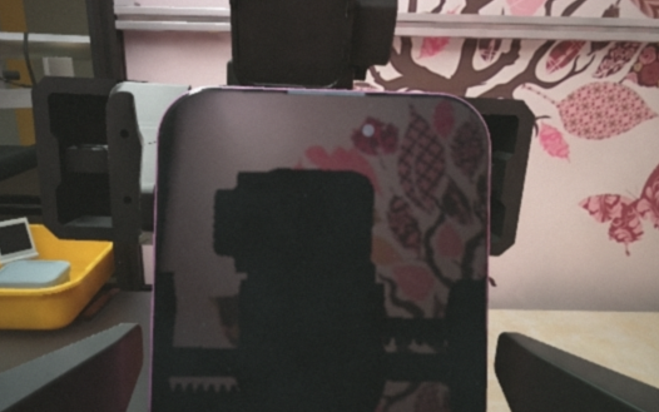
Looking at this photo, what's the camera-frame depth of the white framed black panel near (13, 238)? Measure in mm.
730 mm, roughly.
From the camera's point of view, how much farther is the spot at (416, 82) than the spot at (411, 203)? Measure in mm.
By about 613 mm.
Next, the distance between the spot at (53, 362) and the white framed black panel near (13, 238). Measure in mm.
I get 809 mm.
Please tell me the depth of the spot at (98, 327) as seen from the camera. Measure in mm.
It's about 638 mm away.
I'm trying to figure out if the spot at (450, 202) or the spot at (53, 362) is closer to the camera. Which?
the spot at (53, 362)
